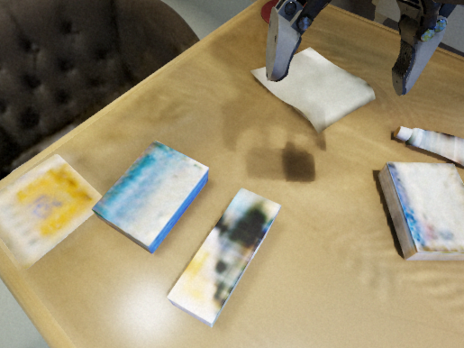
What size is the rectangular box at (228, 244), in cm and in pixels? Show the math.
Physical size ≈ 12.4 cm
Edges: (188, 314), (258, 194)
Size in the image = sqrt((258 - 188)^2 + (314 - 194)^2) = 139 px
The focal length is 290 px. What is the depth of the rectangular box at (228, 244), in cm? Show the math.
Distance from the camera = focal length * physical size / size in the image = 290 * 12.4 / 139 = 25.9 cm
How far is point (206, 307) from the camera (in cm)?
23.1
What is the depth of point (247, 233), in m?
0.261
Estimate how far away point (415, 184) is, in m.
0.303
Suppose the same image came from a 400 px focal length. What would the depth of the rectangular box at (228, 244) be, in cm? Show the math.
Distance from the camera = focal length * physical size / size in the image = 400 * 12.4 / 139 = 35.7 cm
